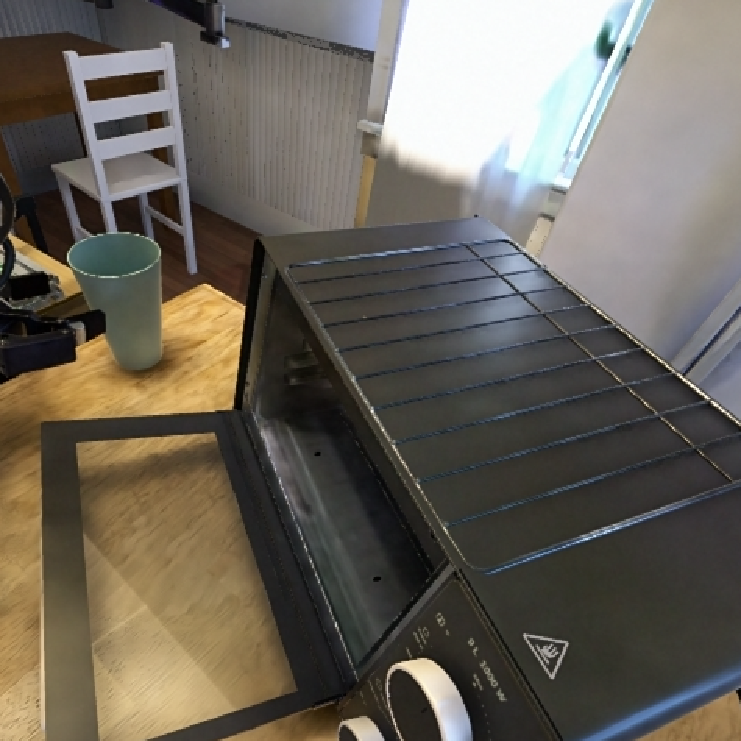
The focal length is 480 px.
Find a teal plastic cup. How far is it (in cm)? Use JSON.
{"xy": [105, 278], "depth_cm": 45.1}
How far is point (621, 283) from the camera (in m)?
1.035
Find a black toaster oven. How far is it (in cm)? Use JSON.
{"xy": [147, 602], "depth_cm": 33.4}
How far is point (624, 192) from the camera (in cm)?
94.7
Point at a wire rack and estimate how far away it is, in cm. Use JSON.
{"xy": [618, 328], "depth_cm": 30.9}
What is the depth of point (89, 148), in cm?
174.1
